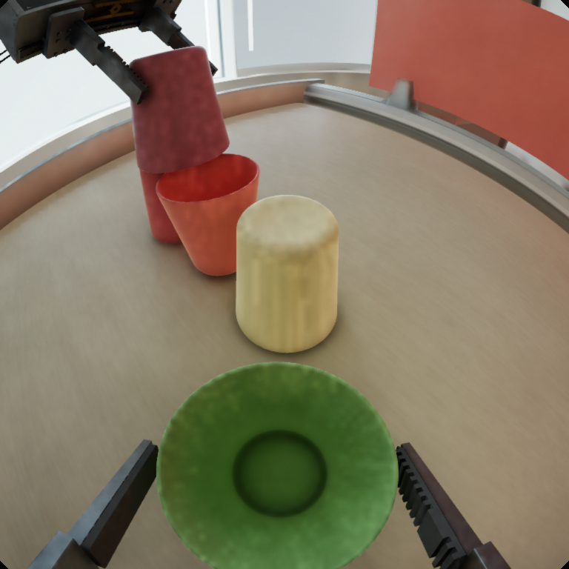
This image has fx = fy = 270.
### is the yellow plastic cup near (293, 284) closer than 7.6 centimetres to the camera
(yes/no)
No

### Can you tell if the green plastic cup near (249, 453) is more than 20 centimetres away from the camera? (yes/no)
No

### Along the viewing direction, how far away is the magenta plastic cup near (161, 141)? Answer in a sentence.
The depth is 15.1 centimetres.

